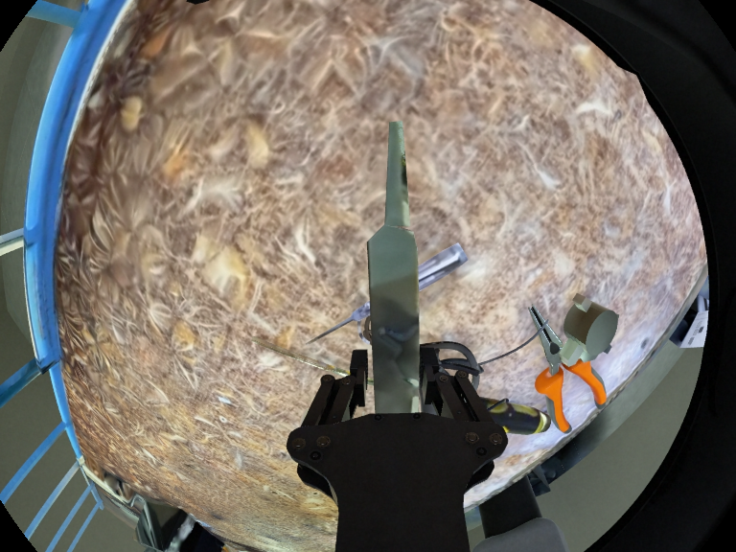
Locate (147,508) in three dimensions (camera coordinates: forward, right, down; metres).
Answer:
(0.387, -0.499, 0.525)

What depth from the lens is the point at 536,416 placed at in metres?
0.210

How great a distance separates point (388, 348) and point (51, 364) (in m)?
0.477

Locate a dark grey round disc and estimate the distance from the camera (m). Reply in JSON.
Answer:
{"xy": [586, 334], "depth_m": 0.168}

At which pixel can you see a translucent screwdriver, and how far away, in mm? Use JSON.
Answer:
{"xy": [450, 264], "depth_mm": 174}

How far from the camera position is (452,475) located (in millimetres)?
87

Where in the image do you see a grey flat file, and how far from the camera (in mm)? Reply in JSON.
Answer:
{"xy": [384, 281], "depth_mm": 150}

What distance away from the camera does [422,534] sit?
0.068m

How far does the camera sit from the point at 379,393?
0.173 m

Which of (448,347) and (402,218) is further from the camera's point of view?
(448,347)

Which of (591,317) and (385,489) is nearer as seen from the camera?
(385,489)

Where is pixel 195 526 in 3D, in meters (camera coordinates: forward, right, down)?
(0.384, -0.360, 0.521)

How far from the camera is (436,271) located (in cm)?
17.6

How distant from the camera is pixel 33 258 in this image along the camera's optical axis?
0.163 meters

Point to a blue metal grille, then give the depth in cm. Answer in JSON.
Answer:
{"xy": [42, 328], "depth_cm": 20.5}

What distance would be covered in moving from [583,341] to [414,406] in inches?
5.13

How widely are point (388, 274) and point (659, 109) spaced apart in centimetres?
14.1

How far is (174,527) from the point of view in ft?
1.107

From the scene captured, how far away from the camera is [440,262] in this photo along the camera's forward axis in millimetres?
175

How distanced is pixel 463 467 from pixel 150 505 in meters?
0.752
